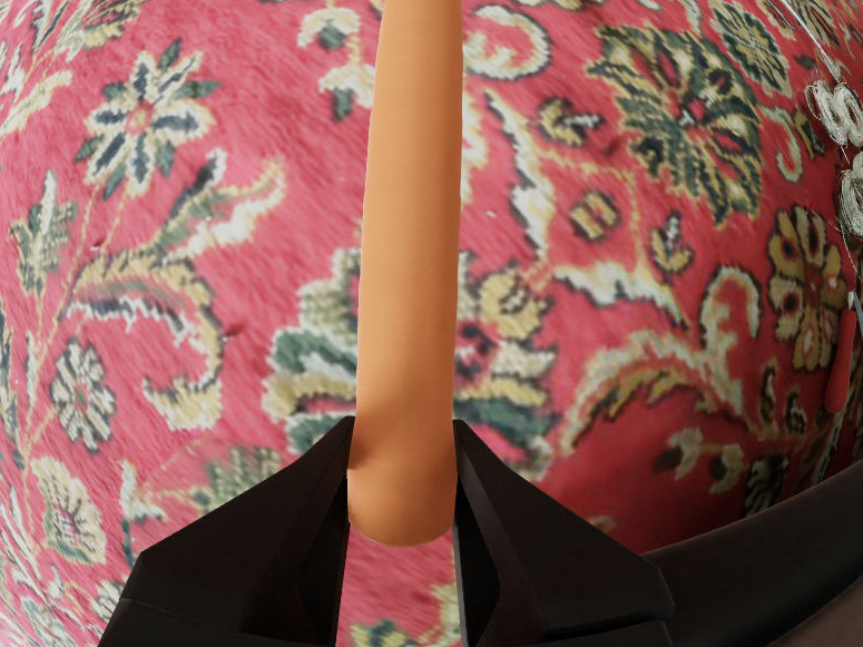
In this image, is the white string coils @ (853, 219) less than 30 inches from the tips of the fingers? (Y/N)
Y.
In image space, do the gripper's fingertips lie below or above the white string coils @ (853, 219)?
Below.
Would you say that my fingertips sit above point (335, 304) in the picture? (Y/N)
N.
